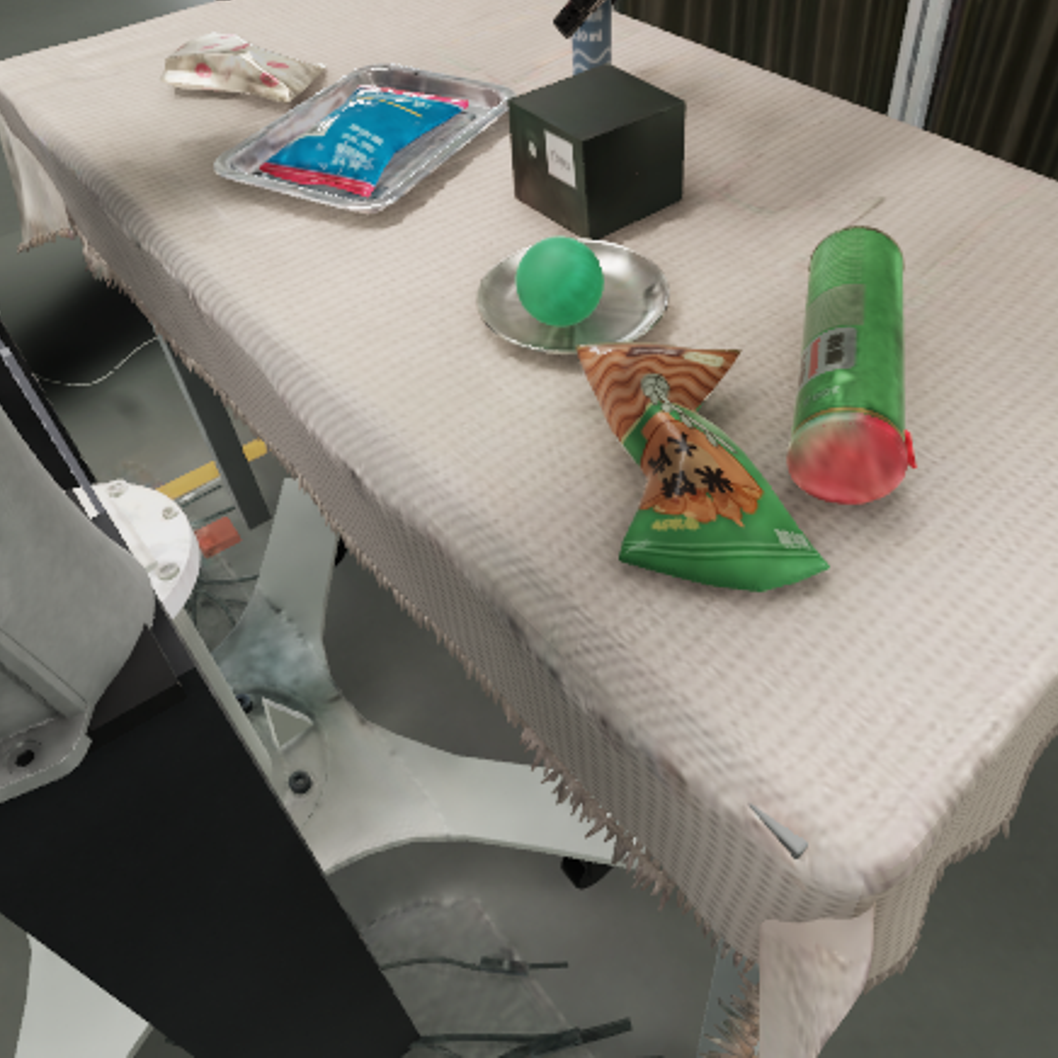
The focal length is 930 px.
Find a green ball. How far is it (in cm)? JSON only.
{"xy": [571, 294], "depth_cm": 62.8}
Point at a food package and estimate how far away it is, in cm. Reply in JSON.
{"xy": [289, 78], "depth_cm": 94.0}
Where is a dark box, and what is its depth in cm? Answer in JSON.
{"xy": [600, 178], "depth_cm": 72.1}
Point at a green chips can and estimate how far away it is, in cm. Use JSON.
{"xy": [852, 370], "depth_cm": 53.3}
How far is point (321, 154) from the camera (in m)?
0.80
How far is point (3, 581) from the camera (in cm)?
39.9
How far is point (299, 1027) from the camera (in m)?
0.80
